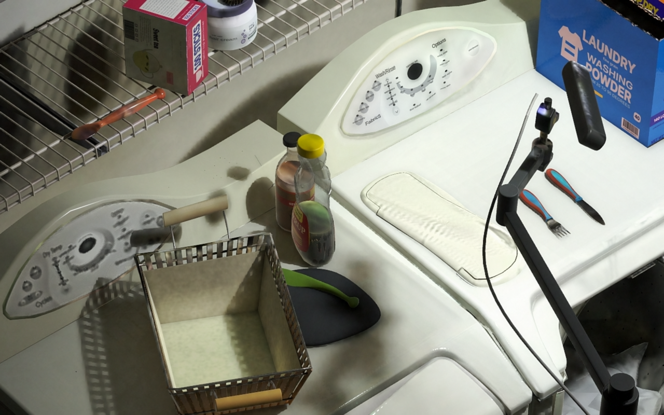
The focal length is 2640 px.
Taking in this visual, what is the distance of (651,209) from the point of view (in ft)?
14.691

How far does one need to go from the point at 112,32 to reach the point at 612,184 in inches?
35.22

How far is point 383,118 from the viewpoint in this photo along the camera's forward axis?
456.6 cm

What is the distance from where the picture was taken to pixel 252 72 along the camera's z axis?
4.863 meters

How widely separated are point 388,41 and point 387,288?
1.558 feet

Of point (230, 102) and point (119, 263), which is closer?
point (119, 263)

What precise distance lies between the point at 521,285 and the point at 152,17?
75.7 centimetres

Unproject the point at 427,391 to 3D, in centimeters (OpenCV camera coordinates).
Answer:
(15.1, 29.2, 419.5)

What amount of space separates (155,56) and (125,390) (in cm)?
52.9

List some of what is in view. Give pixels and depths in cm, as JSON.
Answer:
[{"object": "box", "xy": [176, 59], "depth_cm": 416.0}, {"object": "green utensil", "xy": [296, 278], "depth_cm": 431.4}, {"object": "bottle", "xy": [316, 205], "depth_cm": 428.4}, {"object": "white tub", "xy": [242, 34], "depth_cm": 427.0}]

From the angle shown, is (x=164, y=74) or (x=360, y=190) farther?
(x=360, y=190)

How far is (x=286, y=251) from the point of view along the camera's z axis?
4391mm

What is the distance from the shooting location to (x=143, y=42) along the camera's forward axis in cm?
417.0

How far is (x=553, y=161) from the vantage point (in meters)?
4.565

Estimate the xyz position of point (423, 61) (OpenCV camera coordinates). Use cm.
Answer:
(15.9, -25.3, 459.8)

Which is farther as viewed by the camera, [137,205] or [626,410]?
[137,205]

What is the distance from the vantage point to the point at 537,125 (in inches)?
154.26

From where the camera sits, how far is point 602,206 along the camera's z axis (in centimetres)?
448.3
